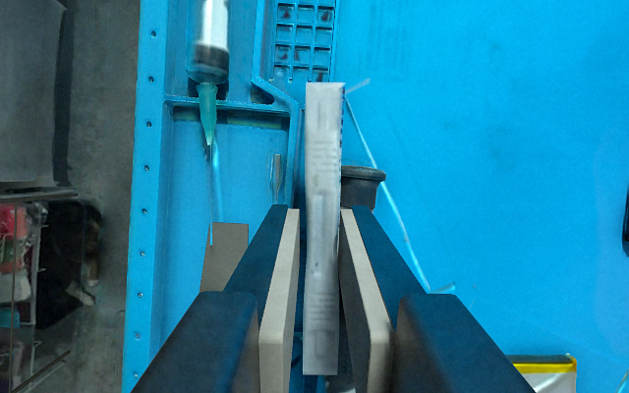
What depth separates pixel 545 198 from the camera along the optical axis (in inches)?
4.73

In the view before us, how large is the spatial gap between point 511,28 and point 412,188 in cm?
6.7

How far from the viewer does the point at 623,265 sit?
4.81 inches

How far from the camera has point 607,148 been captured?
119 mm

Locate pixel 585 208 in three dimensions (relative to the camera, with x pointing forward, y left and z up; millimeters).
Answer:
(120, -102, -5)

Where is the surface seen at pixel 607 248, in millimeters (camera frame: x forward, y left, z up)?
(122, -111, -20)

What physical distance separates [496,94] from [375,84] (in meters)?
0.044

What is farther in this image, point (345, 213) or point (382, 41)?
point (382, 41)

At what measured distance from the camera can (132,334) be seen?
4.54 inches

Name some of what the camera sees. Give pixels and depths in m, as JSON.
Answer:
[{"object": "light grey flat strip", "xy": [323, 151], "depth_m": 0.084}, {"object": "syringe", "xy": [212, 53], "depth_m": 0.103}]

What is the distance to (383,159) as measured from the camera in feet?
0.390

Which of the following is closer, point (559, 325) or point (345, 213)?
point (345, 213)

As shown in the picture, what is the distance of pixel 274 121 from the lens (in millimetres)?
118

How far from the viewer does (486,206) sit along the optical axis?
0.120m

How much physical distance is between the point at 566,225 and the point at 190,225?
142 mm

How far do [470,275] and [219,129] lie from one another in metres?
0.109

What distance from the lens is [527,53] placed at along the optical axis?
116 mm
